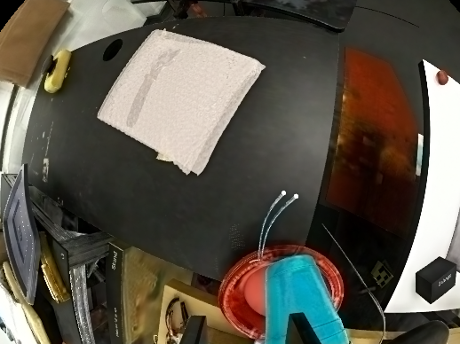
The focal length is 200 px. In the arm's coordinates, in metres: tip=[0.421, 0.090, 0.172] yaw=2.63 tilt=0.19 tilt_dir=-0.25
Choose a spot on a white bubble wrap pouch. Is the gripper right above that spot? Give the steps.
White bubble wrap pouch: pixel (158, 89)
Going straight down, the gripper lands at: (264, 247)
Offset right in the image ≈ -0.176 m
Offset up in the image ≈ 0.235 m
Image right, in the arm's axes = (cos(yaw), sin(yaw)) = (cos(2.63), sin(2.63)) = (-0.872, 0.490)
Image up, in the arm's axes = (-sin(yaw), cos(yaw)) = (-0.490, -0.872)
Move = offset right × image right + offset up × image up = -0.176 × (-0.872, 0.490) + 0.235 × (-0.490, -0.872) = (0.038, -0.291) m
Target = tip + move = (0.421, 0.090) + (0.038, -0.291) = (0.459, -0.201) m
Distance to move = √(0.038² + (-0.291)²) = 0.293 m
Lined up (within 0.02 m)? 0.293 ≥ 0.02, so no
